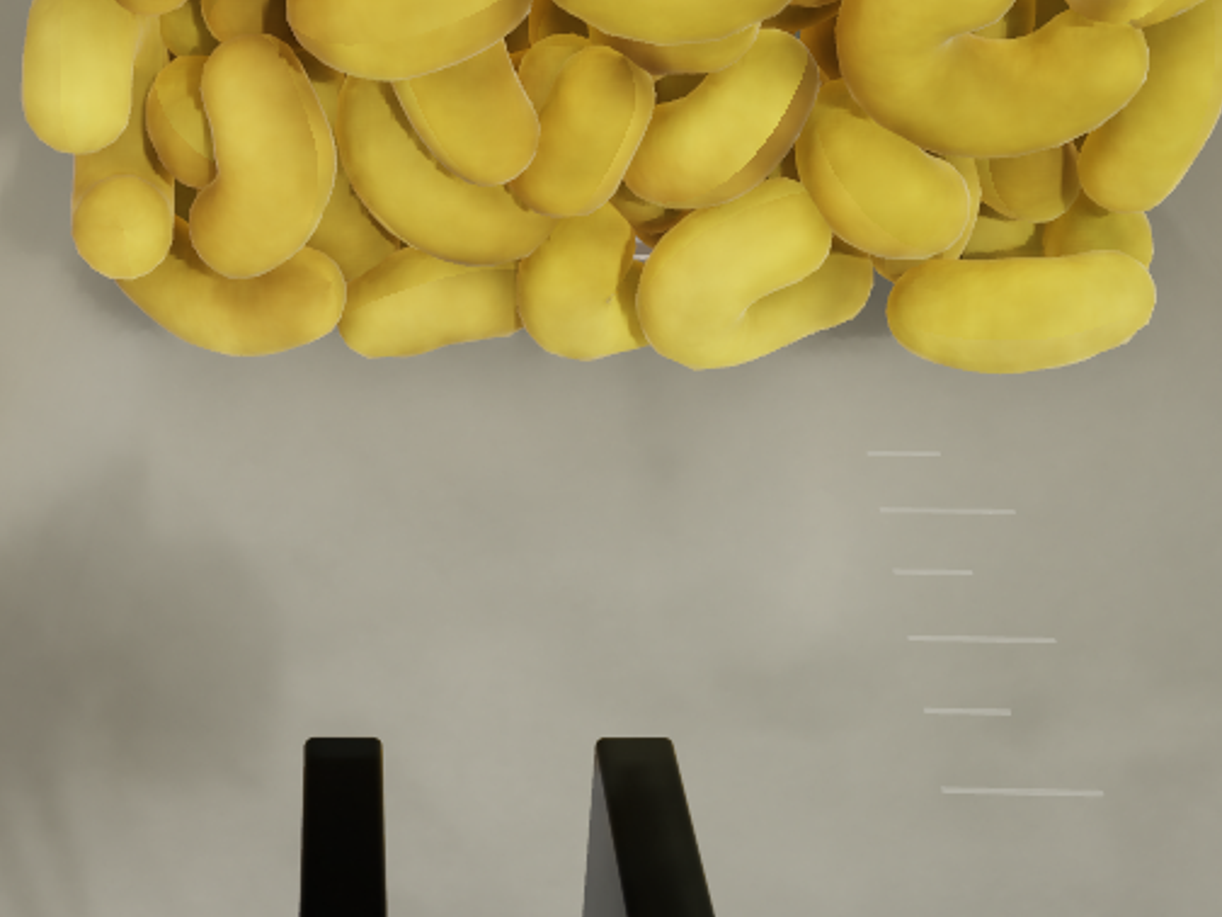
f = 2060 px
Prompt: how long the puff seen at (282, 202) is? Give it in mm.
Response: Approx. 29 millimeters.

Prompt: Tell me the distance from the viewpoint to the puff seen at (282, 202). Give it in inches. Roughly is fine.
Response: Approx. 10 inches.

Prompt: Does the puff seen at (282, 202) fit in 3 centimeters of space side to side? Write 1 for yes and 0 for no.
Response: 1

